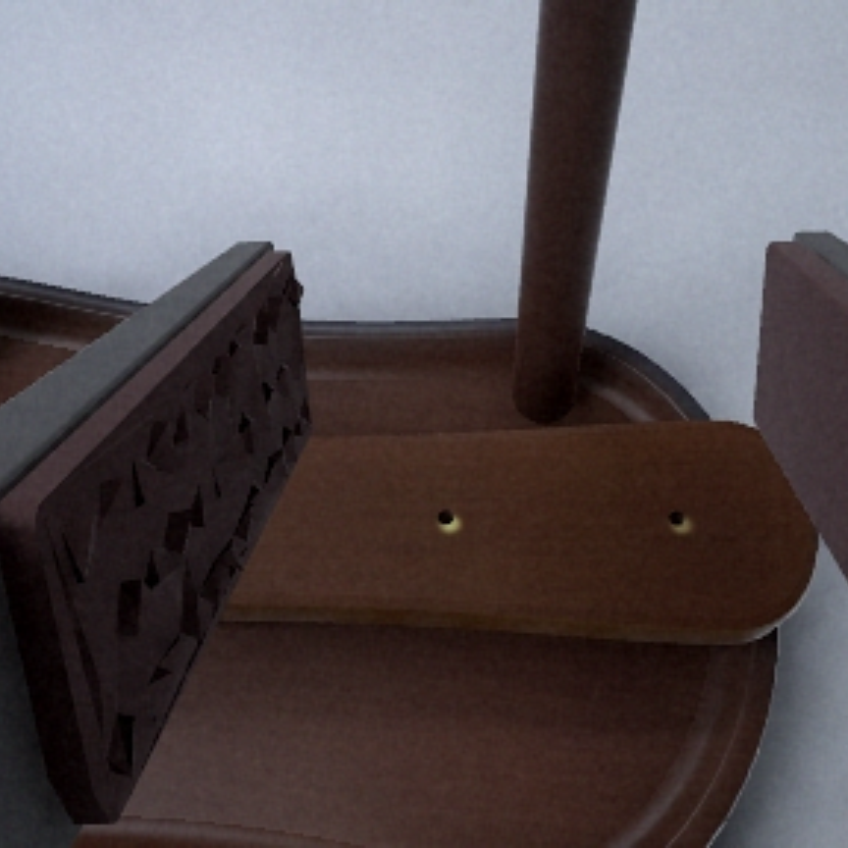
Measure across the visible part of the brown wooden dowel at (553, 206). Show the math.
True span ≈ 1.5 cm
Opposite edges: (524, 202), (603, 214)
Span in the image = √((603 − 524)² + (214 − 202)²) = 80 px
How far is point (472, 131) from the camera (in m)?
0.273
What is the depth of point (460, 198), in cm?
26.4
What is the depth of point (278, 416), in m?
0.086
